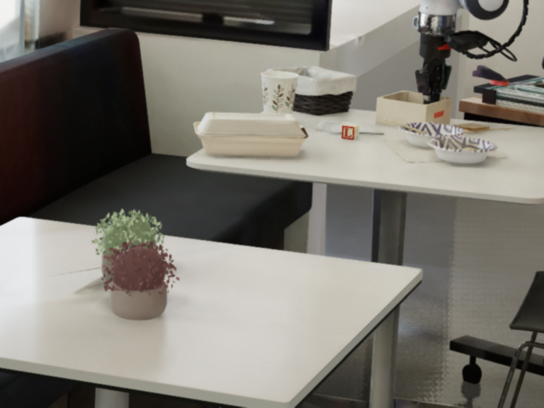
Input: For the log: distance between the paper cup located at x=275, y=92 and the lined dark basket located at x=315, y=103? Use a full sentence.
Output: Going straight from the paper cup located at x=275, y=92 to the lined dark basket located at x=315, y=103 covers 0.18 m.
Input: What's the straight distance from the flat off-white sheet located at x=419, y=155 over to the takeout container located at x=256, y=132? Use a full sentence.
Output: Measured in 3D, the distance from the flat off-white sheet located at x=419, y=155 to the takeout container located at x=256, y=132 is 0.37 m.
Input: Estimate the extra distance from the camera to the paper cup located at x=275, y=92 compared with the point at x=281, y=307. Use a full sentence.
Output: From the camera, the paper cup located at x=275, y=92 is more distant than the point at x=281, y=307 by 1.39 m.
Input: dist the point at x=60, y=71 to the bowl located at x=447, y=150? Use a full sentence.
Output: distance from the point at x=60, y=71 to the bowl located at x=447, y=150 is roughly 1.11 m
